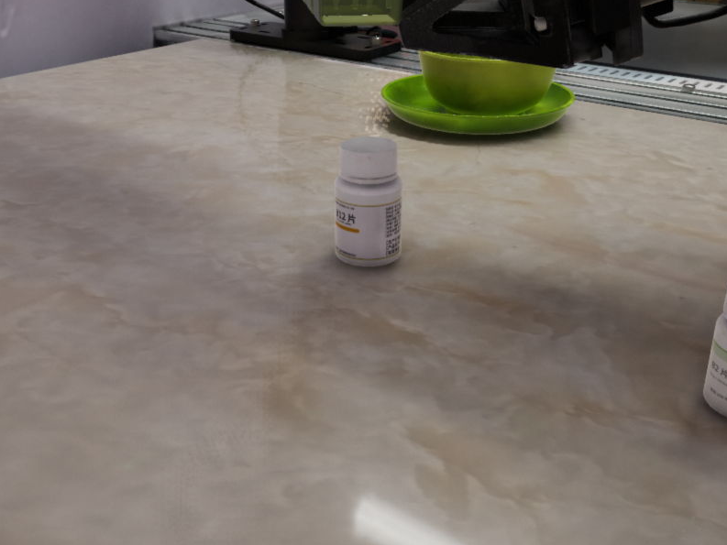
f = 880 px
Question: By how much does the camera's distance to the green plate seen at (x=423, y=113) exceed its distance to pixel (x=379, y=230), in cm? Round it. Format: JSON
Answer: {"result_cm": 21}

Question: Determine whether pixel (x=313, y=47) is positioned farther from the camera than pixel (x=698, y=412). Format: JSON
Answer: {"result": true}

Question: need distance the green plate seen at (x=423, y=113) to pixel (x=379, y=230)
[cm] Round it. Format: JSON
Answer: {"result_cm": 23}

Question: I'd like to know the distance between pixel (x=698, y=412) and pixel (x=221, y=365). [cm] Round it. Format: JSON
Answer: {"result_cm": 18}

Question: How much deeper does pixel (x=556, y=98) sit in the image than pixel (x=512, y=288), in cm? Round it. Format: JSON
Answer: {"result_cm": 29}

Question: Where along the depth axis is pixel (x=221, y=365), counting from the camera, in cm? Round it. Format: JSON
Answer: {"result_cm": 36}

Question: Distance of pixel (x=457, y=360) from the lens, in cm? Round it. Format: JSON
Answer: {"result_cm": 36}

Question: Work out how far pixel (x=556, y=98) is from pixel (x=512, y=288). [cm] Round it. Format: JSON
Answer: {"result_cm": 34}

